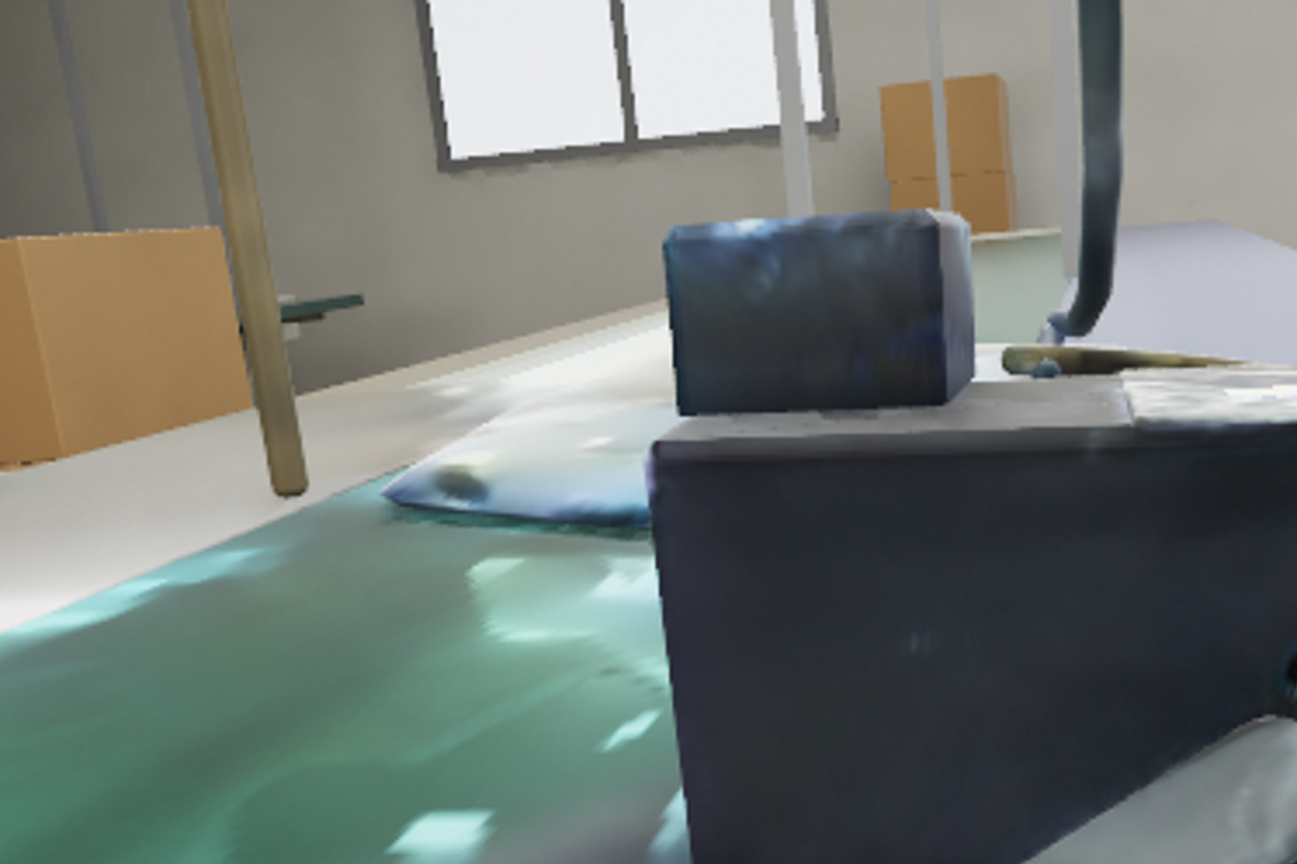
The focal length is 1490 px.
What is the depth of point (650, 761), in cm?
42.7
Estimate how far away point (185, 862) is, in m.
0.386
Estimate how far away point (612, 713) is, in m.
0.472
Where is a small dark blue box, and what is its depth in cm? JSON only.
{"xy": [837, 300], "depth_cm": 33.8}
